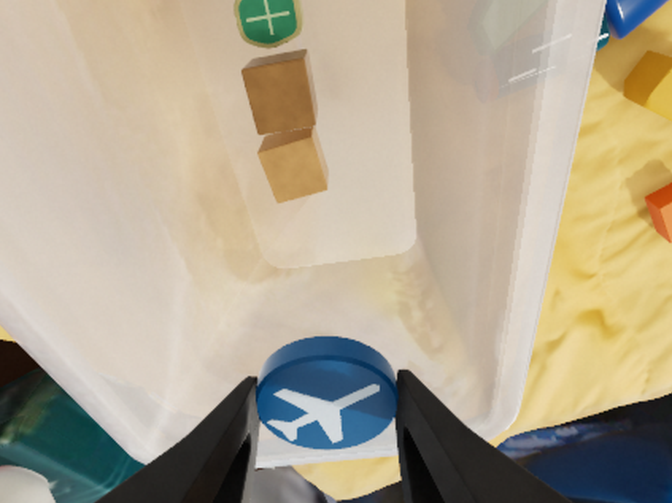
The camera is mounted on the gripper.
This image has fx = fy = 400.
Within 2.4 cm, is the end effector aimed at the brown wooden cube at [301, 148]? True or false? False
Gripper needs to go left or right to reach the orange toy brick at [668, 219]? Right
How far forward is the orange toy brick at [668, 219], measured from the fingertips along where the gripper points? 15.3 cm
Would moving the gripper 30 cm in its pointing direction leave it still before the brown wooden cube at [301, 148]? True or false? False
